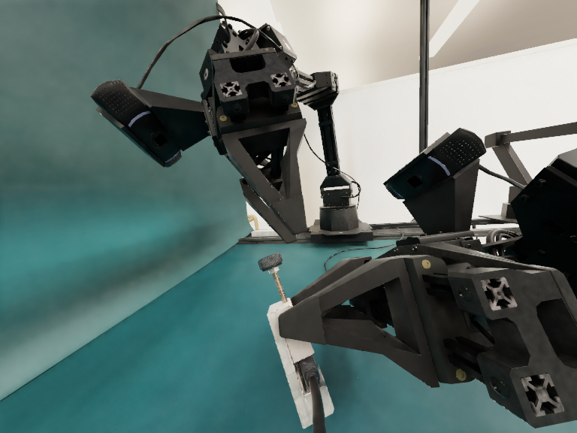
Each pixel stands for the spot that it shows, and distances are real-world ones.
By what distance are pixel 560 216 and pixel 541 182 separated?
0.023m

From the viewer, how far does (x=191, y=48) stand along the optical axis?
537mm

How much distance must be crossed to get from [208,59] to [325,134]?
41.1 centimetres

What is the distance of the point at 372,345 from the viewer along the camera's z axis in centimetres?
9.2

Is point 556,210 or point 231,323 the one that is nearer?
point 556,210

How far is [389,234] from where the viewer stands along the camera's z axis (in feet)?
1.809

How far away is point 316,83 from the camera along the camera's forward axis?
14.63 inches

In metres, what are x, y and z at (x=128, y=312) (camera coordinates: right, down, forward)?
(-0.277, 0.166, 0.297)

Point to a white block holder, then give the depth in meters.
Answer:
(290,352), 0.112 meters

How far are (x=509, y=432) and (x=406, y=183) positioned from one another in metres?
0.195

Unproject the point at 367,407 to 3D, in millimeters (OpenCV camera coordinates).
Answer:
(66, 160, 143)

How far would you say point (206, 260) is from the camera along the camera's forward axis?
500 millimetres

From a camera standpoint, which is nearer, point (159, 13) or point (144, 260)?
point (144, 260)

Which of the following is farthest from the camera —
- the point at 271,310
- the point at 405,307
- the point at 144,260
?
the point at 144,260

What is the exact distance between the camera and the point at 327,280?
0.491 feet

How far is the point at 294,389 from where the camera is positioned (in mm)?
105

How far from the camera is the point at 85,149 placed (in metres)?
0.282

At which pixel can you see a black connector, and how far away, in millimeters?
(309, 372), 103 millimeters

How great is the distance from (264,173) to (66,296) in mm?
339
